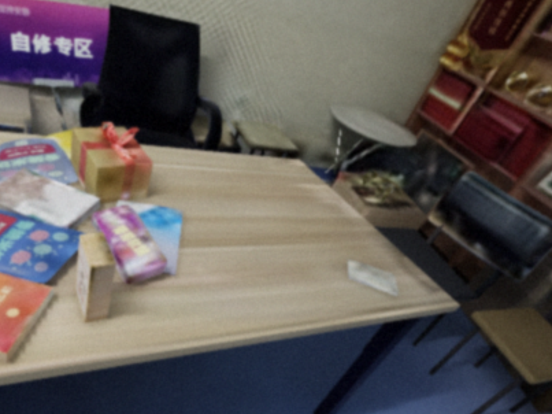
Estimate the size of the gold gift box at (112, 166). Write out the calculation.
Physical size: about 23.3 cm
Endpoints: (106, 122), (117, 201)
Size in pixels = sqrt((117 - 106)^2 + (201 - 122)^2) = 80 px
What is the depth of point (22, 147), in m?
1.122
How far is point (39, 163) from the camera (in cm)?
110.0
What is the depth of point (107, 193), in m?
1.061
